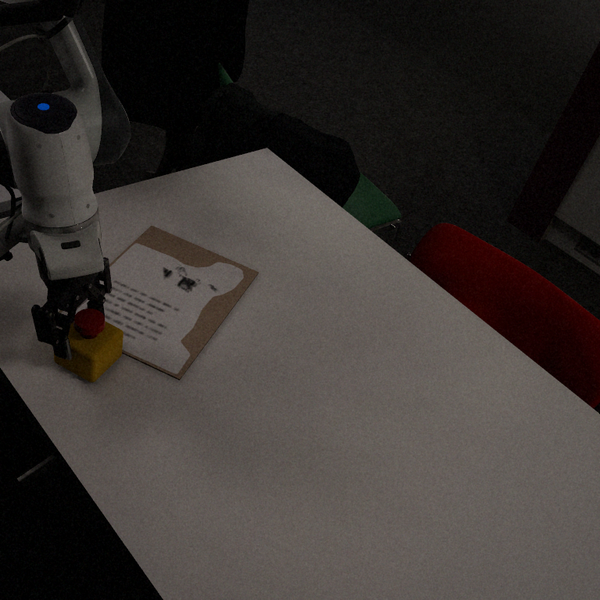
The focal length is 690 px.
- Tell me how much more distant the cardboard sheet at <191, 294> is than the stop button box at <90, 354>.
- Around 0.204 m
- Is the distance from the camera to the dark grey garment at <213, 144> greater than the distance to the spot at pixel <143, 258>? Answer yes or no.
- Yes
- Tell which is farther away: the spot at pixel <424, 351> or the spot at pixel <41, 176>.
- The spot at pixel <424, 351>
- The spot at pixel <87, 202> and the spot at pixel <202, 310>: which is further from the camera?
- The spot at pixel <202, 310>
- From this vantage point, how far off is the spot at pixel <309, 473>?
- Around 0.930 m
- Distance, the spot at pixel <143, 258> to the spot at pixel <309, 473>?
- Around 0.477 m
